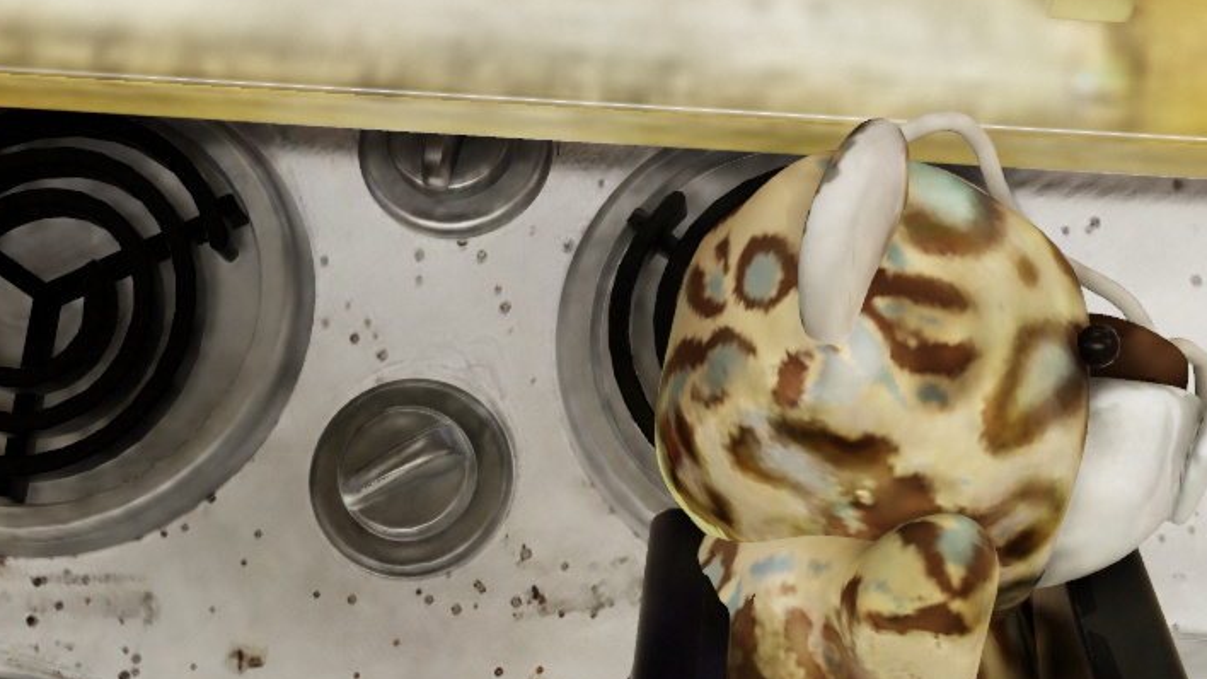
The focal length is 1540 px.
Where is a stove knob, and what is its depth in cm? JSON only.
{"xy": [411, 497], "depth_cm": 39.3}
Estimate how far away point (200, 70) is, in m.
0.165
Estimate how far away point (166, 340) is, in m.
0.410
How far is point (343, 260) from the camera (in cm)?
42.0
